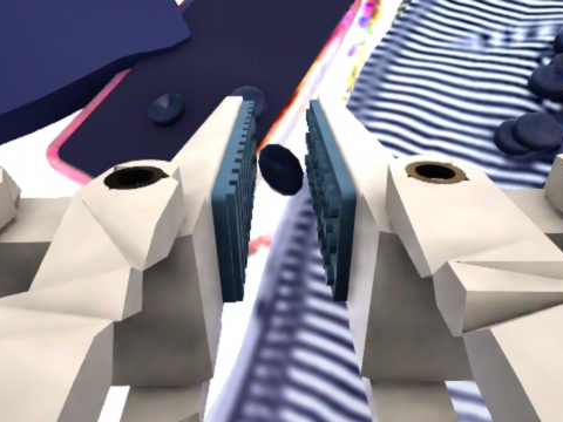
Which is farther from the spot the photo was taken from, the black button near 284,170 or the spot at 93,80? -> The spot at 93,80
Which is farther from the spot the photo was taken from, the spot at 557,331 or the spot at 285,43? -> The spot at 285,43
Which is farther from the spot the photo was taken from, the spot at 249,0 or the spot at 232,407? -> The spot at 249,0
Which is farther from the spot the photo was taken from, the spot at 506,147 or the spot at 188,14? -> The spot at 188,14
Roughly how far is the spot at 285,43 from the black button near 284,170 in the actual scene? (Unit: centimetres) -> Approximately 8.1 centimetres
